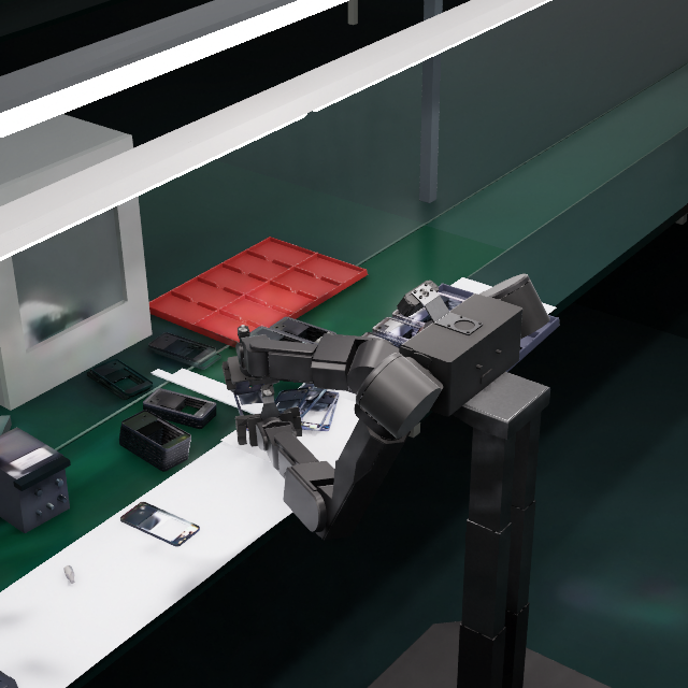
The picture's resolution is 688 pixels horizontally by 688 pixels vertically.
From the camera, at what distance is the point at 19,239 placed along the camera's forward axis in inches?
89.41

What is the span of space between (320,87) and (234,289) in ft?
3.877

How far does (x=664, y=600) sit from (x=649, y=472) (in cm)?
61.2

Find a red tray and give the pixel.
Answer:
[224,291]

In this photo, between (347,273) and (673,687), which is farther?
(347,273)

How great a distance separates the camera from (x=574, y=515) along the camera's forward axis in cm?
425.0

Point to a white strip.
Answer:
(194, 385)

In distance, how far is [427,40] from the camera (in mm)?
3064

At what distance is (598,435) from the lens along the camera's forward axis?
4.619 meters

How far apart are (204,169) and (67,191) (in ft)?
7.633

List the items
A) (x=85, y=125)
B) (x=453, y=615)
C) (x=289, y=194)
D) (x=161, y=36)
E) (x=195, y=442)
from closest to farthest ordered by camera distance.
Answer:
1. (x=161, y=36)
2. (x=195, y=442)
3. (x=85, y=125)
4. (x=453, y=615)
5. (x=289, y=194)

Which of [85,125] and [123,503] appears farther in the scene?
[85,125]

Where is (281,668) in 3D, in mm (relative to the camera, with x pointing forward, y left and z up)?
(3690, 163, -838)

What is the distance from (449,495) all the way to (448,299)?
2.634ft

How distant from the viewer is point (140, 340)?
3.699 metres

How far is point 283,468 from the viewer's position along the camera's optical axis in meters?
2.999

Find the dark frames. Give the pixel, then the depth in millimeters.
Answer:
[115, 375], 3518 millimeters

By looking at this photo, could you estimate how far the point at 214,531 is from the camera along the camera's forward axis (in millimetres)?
2999

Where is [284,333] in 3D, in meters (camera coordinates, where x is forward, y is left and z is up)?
(3.605, 0.151, 0.026)

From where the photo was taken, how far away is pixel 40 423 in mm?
3364
